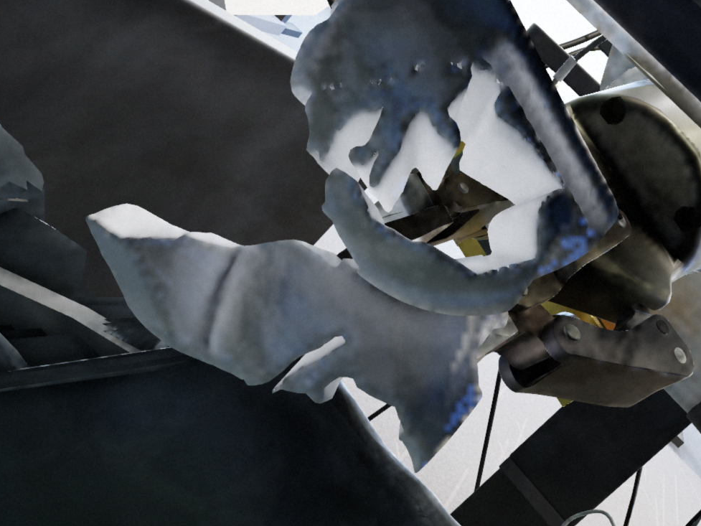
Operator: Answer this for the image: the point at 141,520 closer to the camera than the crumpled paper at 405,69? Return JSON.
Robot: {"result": false}
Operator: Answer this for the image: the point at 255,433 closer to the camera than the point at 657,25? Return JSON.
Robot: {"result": false}
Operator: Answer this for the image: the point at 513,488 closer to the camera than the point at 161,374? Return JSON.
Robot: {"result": false}
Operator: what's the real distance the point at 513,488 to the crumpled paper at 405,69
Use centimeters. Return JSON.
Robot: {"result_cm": 83.2}
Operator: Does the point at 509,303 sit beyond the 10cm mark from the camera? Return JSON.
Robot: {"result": true}
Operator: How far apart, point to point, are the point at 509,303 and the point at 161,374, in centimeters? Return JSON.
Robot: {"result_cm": 15.4}
